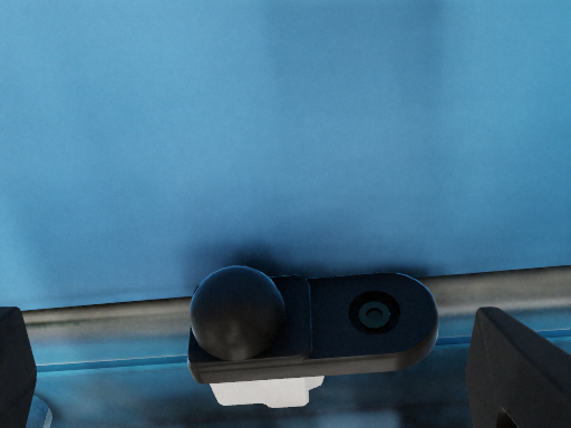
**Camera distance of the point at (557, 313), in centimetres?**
About 16.2 centimetres

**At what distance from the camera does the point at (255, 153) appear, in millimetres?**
About 126 millimetres

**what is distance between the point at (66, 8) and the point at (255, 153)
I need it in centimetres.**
About 4.1 centimetres

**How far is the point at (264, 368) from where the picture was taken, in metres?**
About 0.139 metres

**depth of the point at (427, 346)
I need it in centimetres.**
About 13.9 centimetres

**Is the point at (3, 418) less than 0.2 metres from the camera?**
Yep

